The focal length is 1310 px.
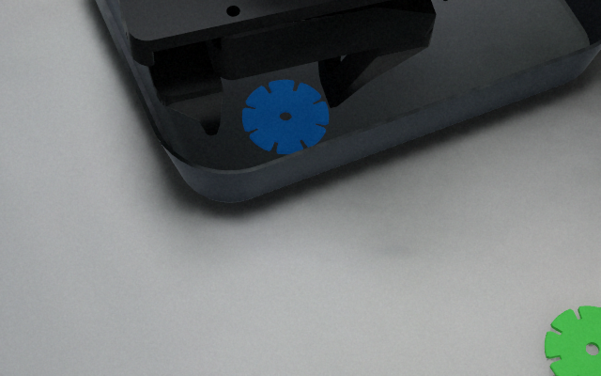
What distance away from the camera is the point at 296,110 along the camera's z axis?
49.5 cm

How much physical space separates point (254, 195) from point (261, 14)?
10.9cm

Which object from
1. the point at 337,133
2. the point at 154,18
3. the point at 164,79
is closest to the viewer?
the point at 154,18

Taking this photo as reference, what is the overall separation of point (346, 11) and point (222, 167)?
0.354ft

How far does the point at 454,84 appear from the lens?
50.5 cm

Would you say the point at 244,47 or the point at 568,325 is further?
the point at 568,325

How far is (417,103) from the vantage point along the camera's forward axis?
0.500 m

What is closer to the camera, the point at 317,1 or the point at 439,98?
the point at 317,1

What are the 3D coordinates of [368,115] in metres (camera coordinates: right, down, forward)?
(0.026, -0.028, 0.497)

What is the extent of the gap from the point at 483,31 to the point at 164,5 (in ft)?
0.580

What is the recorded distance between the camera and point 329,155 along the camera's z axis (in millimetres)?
465

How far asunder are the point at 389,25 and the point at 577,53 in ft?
0.324

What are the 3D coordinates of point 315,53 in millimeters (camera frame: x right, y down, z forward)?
(4, -42, 404)

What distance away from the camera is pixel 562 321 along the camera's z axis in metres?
0.457

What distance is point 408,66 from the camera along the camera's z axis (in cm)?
50.9

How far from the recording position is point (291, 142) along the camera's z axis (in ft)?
1.601

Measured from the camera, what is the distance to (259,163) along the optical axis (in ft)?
1.593

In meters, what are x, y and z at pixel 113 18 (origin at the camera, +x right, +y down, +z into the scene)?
(-0.073, -0.066, 0.512)

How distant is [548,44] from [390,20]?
131 millimetres

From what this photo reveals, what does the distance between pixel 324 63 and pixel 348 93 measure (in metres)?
0.019

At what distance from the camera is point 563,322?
45.6 cm

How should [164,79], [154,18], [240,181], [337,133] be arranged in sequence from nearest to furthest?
[154,18] < [164,79] < [240,181] < [337,133]
